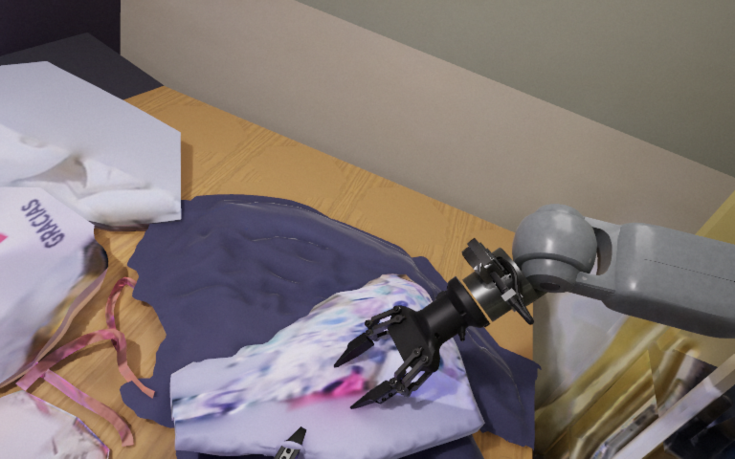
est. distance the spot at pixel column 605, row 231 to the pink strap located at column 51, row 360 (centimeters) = 71
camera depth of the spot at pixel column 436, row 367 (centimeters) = 60
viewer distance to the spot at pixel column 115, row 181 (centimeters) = 92
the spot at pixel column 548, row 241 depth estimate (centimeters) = 56
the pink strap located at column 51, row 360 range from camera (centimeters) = 65
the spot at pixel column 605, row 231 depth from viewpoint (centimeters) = 58
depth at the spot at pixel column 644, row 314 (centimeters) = 57
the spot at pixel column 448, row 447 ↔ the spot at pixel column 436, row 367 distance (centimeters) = 16
